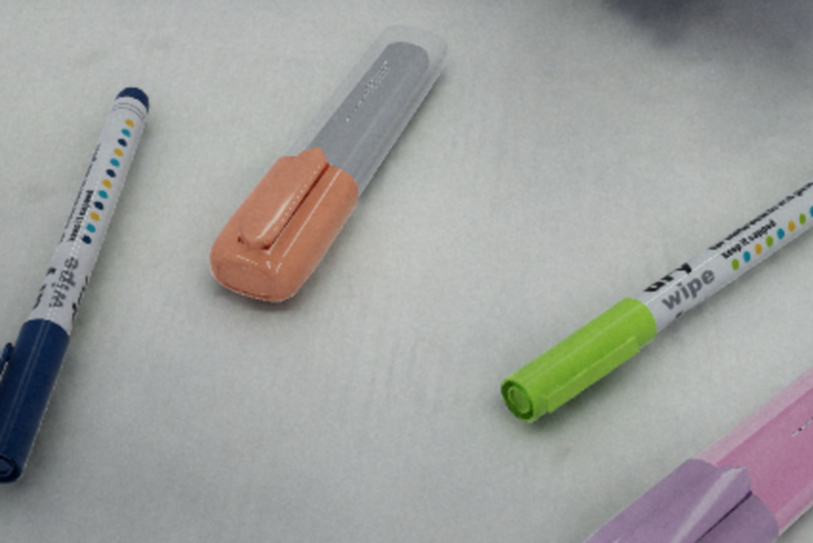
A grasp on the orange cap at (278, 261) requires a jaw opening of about 2.6 centimeters.
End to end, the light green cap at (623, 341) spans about 4.4 centimeters.
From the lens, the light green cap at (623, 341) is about 31.0 centimeters away.
